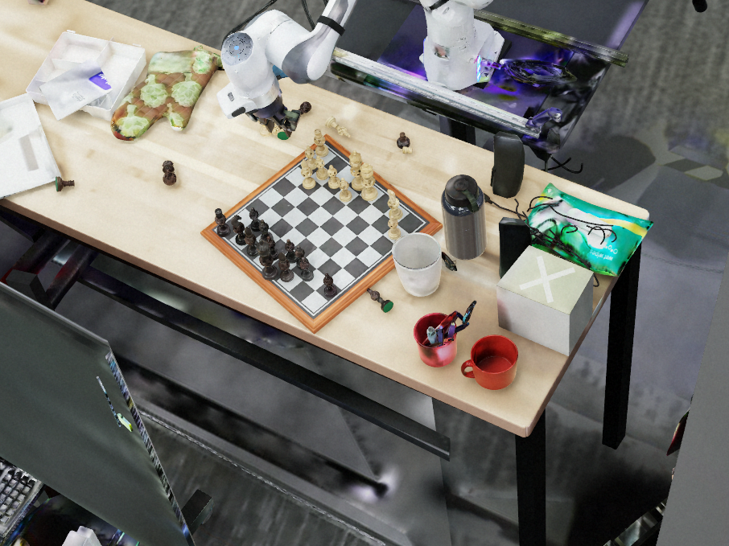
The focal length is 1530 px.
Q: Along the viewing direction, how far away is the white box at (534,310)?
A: about 3.05 m
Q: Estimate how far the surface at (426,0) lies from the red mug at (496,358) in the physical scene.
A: about 0.88 m
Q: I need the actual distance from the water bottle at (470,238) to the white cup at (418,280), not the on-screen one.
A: about 0.15 m
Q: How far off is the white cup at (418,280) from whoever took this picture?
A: about 3.16 m
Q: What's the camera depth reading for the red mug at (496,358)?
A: about 3.13 m
